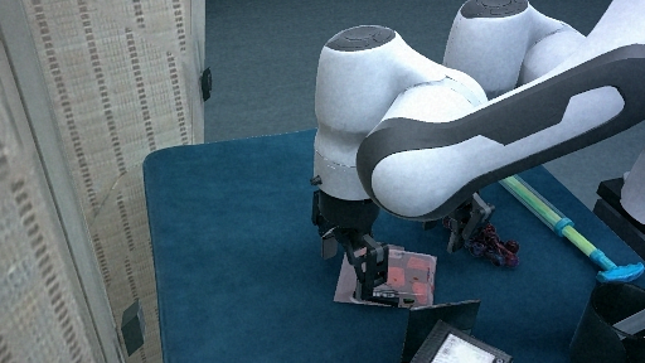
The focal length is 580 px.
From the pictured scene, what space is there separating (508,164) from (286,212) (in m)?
0.51

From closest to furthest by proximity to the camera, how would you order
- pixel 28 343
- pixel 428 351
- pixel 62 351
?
pixel 28 343 < pixel 62 351 < pixel 428 351

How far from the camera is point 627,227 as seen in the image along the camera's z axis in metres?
0.93

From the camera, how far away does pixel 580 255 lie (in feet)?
2.85

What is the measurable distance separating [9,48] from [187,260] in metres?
0.51

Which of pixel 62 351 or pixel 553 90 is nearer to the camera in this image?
pixel 553 90

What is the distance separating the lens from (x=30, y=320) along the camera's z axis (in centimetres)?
44.3

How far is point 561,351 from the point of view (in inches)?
28.59

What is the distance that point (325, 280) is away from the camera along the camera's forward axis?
810mm

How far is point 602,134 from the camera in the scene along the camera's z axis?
0.43 metres

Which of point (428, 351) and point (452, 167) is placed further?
point (428, 351)

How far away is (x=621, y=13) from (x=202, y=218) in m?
0.66

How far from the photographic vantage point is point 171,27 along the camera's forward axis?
40.42 inches

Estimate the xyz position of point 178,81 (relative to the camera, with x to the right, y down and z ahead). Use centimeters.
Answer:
(-27.2, -18.9, 108.6)

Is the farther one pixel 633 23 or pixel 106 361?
pixel 106 361

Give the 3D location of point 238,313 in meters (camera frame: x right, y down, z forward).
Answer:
(-0.110, 0.173, 0.758)

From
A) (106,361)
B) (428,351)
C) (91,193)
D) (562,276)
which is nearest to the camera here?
(106,361)

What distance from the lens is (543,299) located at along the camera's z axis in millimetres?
796

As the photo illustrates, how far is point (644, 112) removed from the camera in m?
0.42

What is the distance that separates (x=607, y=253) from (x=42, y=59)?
3.031 ft

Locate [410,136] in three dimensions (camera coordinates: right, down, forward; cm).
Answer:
(7.3, -3.7, 47.8)

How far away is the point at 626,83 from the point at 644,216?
0.59 meters

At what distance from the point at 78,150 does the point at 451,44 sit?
0.69 m
